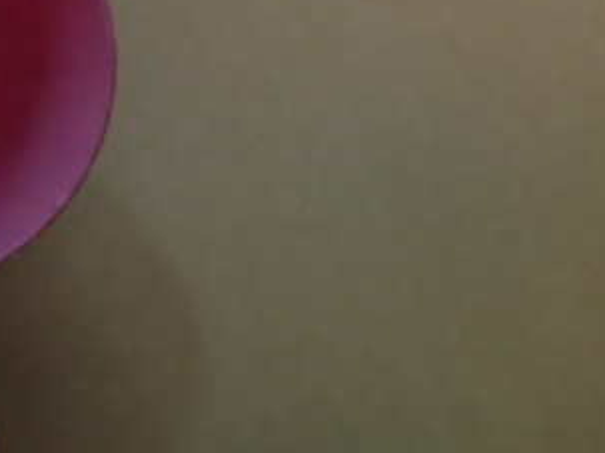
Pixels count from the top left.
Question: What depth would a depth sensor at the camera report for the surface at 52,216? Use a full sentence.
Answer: The camera sees the surface at 52,216 at a depth of 20.8 cm.

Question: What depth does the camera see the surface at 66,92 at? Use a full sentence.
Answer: The camera is separated from the surface at 66,92 by 22.3 cm.

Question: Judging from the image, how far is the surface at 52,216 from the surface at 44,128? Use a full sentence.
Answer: Measured point to point, the surface at 52,216 and the surface at 44,128 are 2.6 cm apart.

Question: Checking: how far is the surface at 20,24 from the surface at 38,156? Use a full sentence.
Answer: Measured point to point, the surface at 20,24 and the surface at 38,156 are 3.0 cm apart.

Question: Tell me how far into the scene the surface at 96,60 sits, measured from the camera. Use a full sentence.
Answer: The distance from the camera to the surface at 96,60 comes out to 21.3 cm.

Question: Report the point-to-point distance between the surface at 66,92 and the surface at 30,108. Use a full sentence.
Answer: The surface at 66,92 and the surface at 30,108 sit about 1.5 cm from each other.

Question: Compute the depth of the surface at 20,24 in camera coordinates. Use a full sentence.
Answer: The estimated depth of the surface at 20,24 from the camera is 23.8 cm.

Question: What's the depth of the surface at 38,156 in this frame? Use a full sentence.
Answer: The range from the camera to the surface at 38,156 is 22.5 cm.

